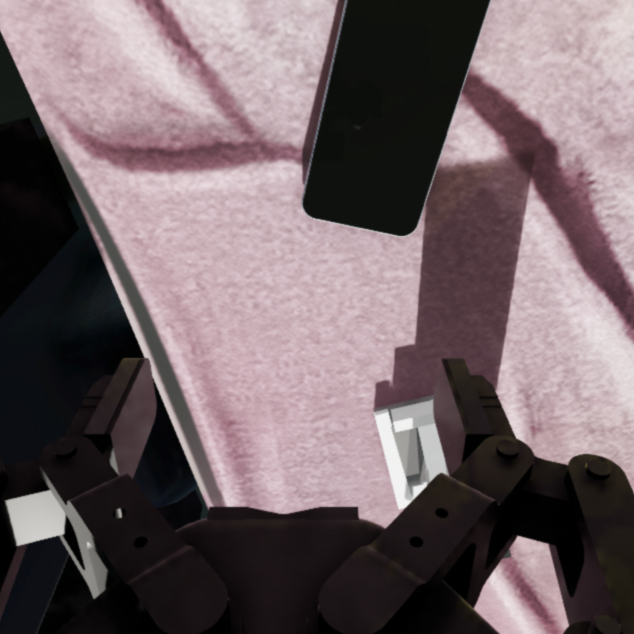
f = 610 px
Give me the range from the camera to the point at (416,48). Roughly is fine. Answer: 32 cm
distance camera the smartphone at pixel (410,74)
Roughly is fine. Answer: 32 cm
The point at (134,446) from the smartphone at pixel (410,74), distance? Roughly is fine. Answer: 25 cm
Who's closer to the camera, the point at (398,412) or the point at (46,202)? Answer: the point at (398,412)
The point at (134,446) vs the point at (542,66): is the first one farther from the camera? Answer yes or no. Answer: no
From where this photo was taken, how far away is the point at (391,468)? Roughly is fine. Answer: 46 cm
